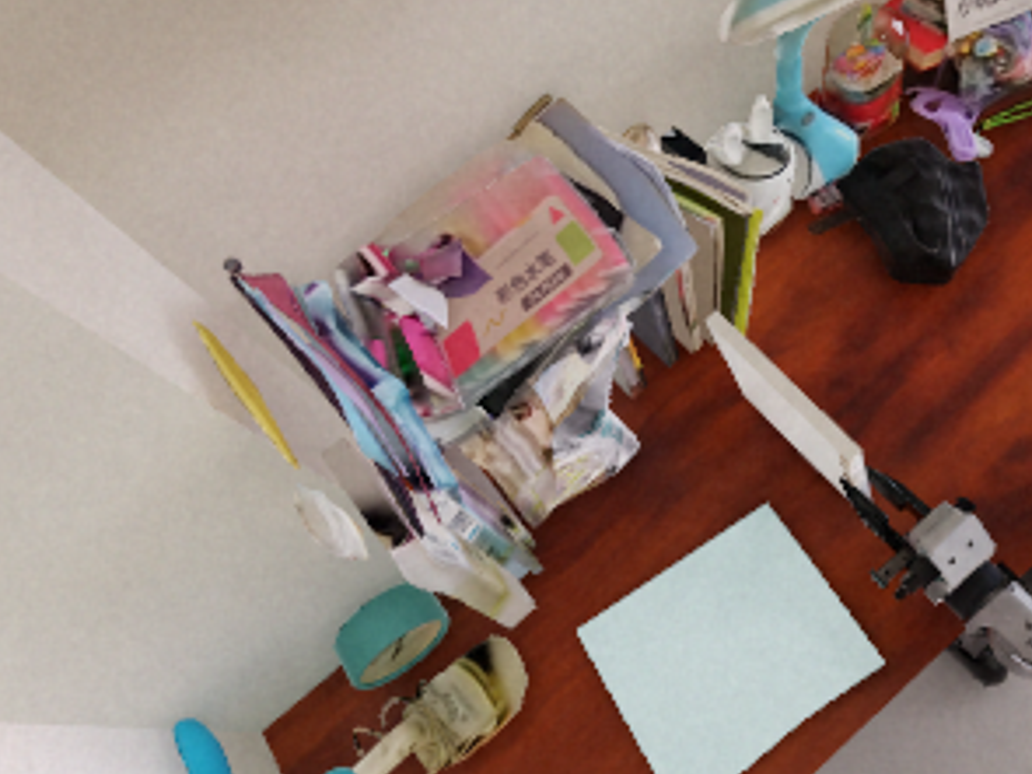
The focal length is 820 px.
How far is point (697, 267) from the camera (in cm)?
85.0
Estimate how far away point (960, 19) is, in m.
0.951
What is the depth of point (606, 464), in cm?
85.2
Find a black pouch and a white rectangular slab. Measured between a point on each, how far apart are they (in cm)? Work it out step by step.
Black pouch: pixel (911, 180), depth: about 95.1 cm
White rectangular slab: pixel (799, 404), depth: about 67.3 cm
Gap in the image plane: about 31.5 cm
Depth gap = 95.1 - 67.3 = 27.8 cm
Total distance = sqrt(gap in the image plane^2 + depth gap^2) = sqrt(31.5^2 + 27.8^2) = 42.0 cm
